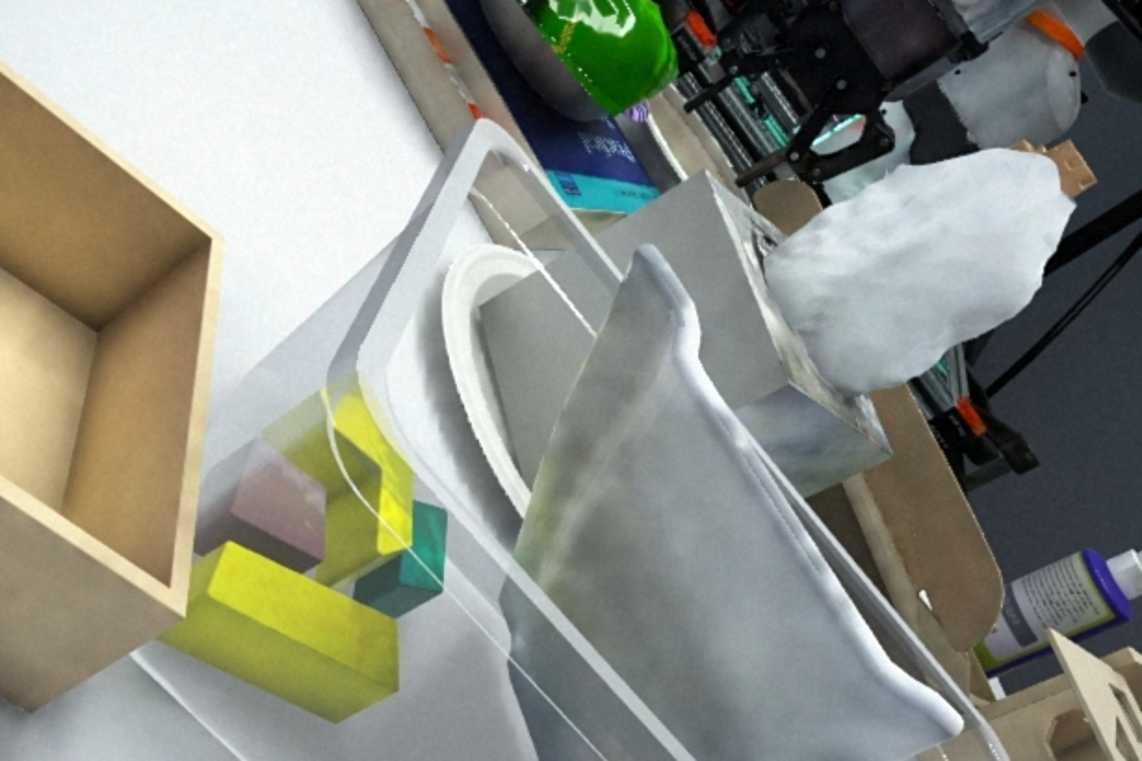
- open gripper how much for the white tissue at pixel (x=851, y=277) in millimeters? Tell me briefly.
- About 78 mm.
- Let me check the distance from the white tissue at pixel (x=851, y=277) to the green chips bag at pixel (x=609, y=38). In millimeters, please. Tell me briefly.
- The distance is about 206 mm.
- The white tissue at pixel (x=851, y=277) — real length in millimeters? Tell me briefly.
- 123 mm end to end.
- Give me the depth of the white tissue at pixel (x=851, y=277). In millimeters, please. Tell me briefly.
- 558 mm or so.
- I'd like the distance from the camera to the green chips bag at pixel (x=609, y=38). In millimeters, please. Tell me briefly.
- Its depth is about 686 mm.
